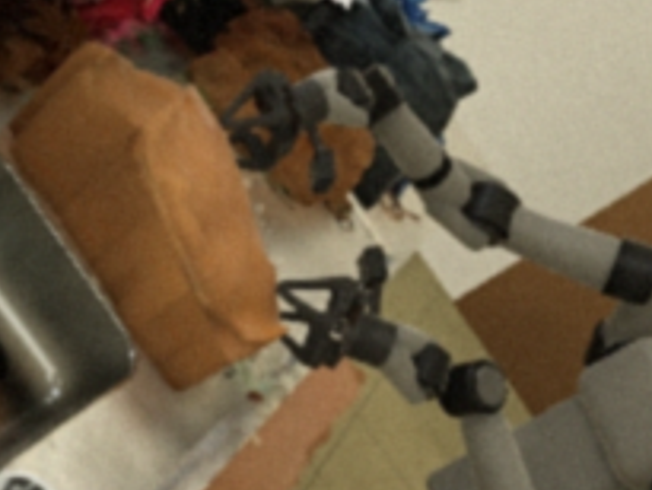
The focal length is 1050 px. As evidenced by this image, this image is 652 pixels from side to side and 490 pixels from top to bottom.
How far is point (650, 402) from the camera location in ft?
4.85

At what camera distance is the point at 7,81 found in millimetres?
1158

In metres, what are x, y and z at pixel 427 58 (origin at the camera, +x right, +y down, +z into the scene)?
(0.170, -0.322, 1.926)

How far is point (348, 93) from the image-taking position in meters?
1.34

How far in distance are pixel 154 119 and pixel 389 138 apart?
455mm

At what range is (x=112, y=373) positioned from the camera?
1044mm

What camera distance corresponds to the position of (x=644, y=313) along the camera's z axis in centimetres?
156.4

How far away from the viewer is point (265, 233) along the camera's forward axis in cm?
153.9

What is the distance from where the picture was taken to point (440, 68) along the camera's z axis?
6.401ft

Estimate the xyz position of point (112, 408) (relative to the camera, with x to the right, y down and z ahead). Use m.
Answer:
(-0.200, 0.153, 0.960)

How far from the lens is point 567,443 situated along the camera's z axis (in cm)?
155.2

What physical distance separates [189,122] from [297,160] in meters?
0.58
